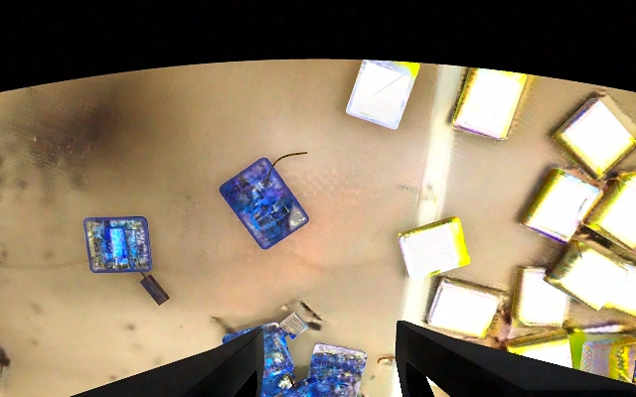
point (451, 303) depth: 20.5 cm
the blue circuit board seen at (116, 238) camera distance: 20.0 cm
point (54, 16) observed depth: 2.4 cm
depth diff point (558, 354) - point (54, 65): 19.6 cm
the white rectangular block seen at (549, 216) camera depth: 19.7 cm
